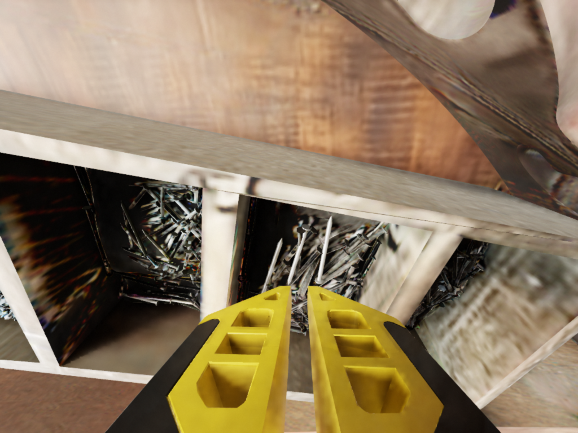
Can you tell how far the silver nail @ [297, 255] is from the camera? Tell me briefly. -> Roughly 4.5in.
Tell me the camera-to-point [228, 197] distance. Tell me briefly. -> Its depth is about 3.1in.
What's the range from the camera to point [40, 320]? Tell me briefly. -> 4.3in or so.
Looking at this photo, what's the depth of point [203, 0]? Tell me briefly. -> About 4.8in.
